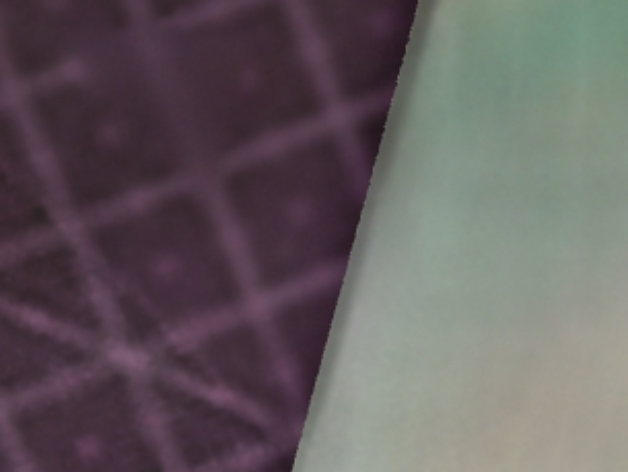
Checking: how far is the spot at pixel [145, 359] from my camera right now (centimetres)? No need to be exact.
Answer:
It's 9 centimetres away.
Tell me the distance between the spot at pixel [521, 104] and the spot at pixel [519, 396]. [centimetres] No need to be exact.
Answer:
About 2 centimetres.
i need the depth for the spot at pixel [519, 396]
[centimetres] No need to be exact.
Answer:
The spot at pixel [519, 396] sits about 9 centimetres away.
4 centimetres — is the spot at pixel [33, 442] closer than that to the camera? Yes or no?
Answer:
No
Estimate depth: the spot at pixel [521, 104]. [centimetres] No need to be exact.
Answer:
9 centimetres, roughly.
Give the depth of the spot at pixel [309, 281] relative to the camera. [centimetres] No need to be exact.
Answer:
It's roughly 9 centimetres from the lens.
Depth reading at the spot at pixel [357, 198] (centimetres)? No need to be exact.
Answer:
It's about 9 centimetres away.
The spot at pixel [501, 349] is how far from the camera (centimetres)? No need to be exact.
Answer:
Roughly 9 centimetres.
